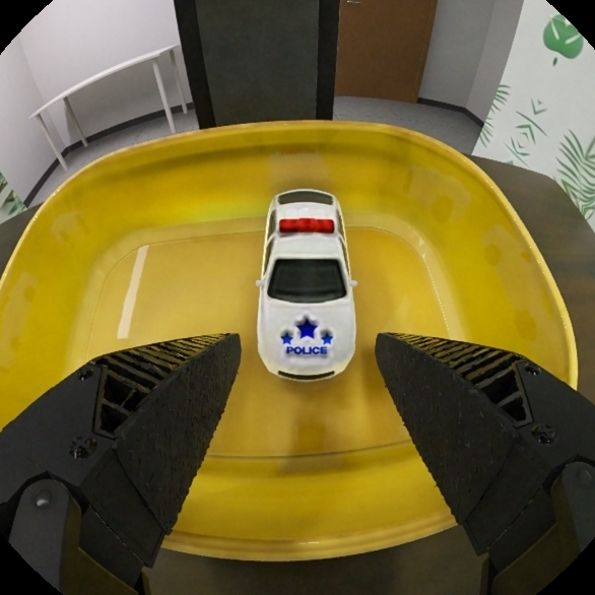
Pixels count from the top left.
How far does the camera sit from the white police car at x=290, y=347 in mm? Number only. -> 101
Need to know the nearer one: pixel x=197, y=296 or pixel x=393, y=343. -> pixel x=393, y=343
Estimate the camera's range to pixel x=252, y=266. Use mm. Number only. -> 146
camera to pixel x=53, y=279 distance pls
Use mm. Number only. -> 105
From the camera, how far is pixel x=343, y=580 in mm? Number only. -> 68
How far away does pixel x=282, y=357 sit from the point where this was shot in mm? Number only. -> 101
